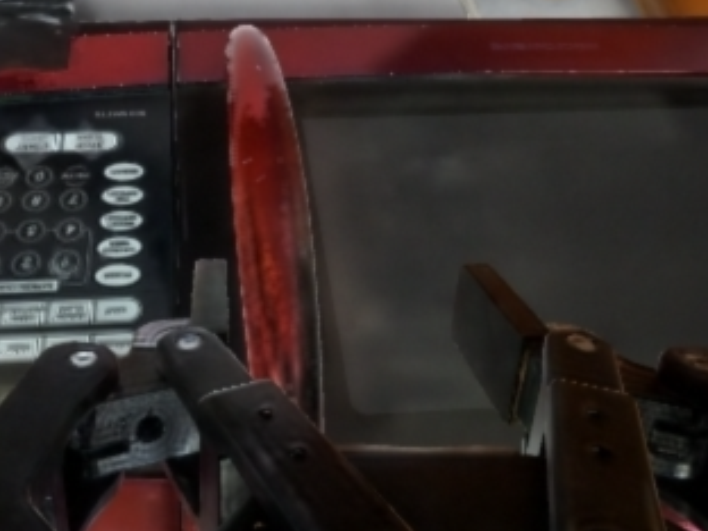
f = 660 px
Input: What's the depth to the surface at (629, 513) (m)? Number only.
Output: 0.086
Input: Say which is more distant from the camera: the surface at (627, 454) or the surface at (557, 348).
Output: surface at (557, 348)
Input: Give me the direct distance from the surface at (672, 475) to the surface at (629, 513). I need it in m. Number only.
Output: 0.054
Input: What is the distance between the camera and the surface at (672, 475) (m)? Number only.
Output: 0.133
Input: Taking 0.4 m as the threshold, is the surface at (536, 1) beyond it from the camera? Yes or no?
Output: Yes.
